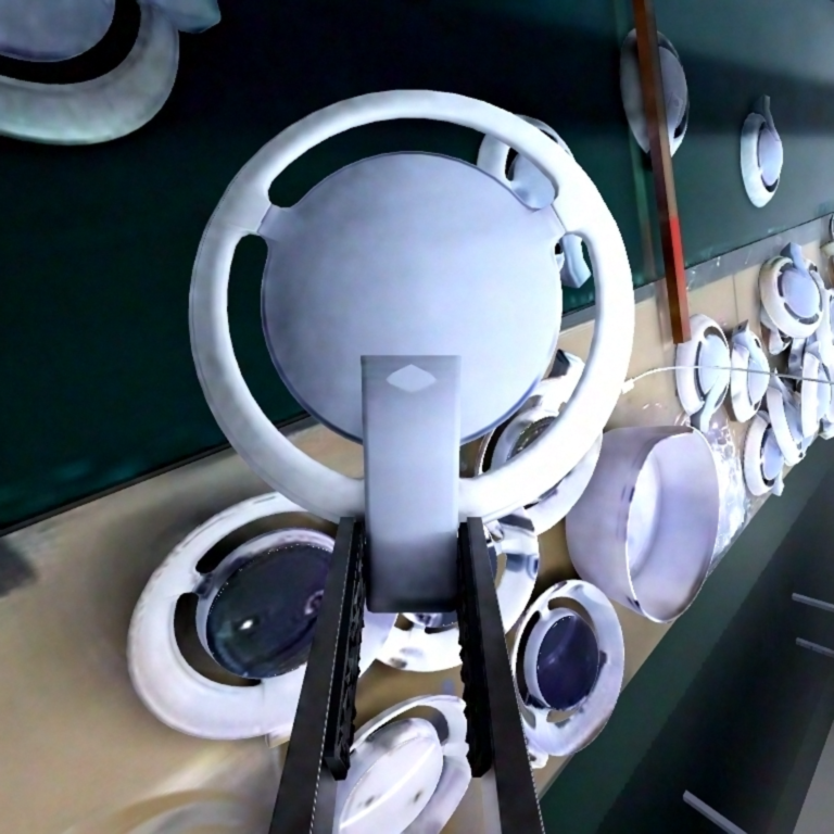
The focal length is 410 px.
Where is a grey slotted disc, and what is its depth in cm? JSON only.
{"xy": [155, 72], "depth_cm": 19.7}
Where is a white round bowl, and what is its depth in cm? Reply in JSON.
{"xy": [640, 547], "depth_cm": 45.6}
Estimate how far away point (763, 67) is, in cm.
64.9
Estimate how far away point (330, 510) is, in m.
0.121
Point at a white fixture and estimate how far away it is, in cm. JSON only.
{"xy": [759, 150], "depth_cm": 60.6}
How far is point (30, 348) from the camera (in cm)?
18.5
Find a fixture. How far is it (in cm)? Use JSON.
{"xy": [275, 623], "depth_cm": 21.0}
